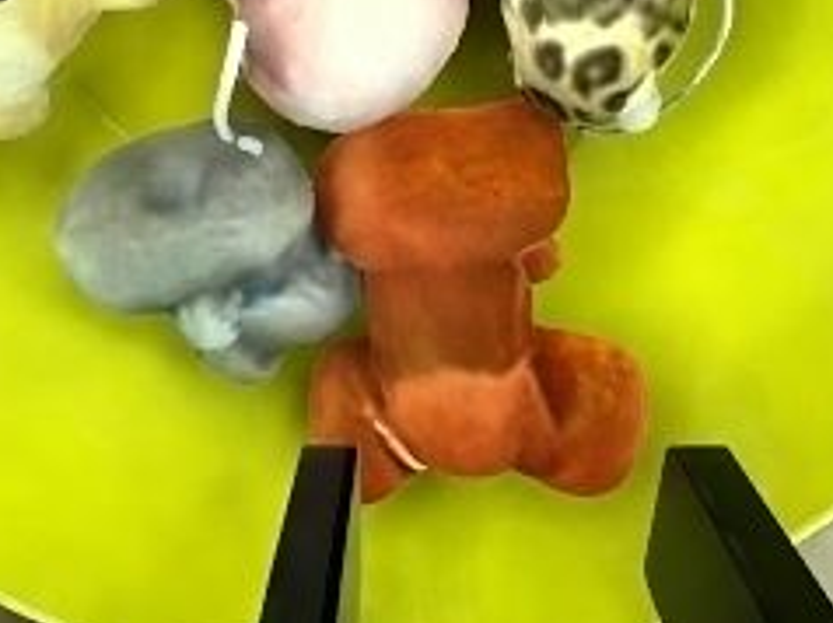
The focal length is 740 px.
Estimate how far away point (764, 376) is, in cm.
13.4
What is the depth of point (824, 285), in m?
0.132
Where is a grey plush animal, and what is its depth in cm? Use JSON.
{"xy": [225, 274], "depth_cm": 12.7}
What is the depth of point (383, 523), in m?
0.164
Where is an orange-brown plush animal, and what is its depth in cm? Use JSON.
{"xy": [484, 386], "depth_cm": 13.1}
